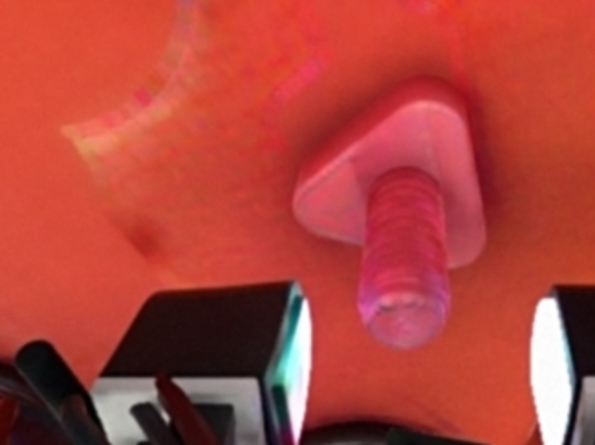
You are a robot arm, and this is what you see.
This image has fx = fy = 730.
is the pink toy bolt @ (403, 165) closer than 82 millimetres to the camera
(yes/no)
No
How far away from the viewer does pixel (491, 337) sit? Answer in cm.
21.7 centimetres
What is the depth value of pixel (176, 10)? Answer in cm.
17.1 centimetres
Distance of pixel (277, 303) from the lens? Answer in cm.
12.8 centimetres
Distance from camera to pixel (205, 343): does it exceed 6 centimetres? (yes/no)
Yes
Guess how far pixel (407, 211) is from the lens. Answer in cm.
15.5 centimetres
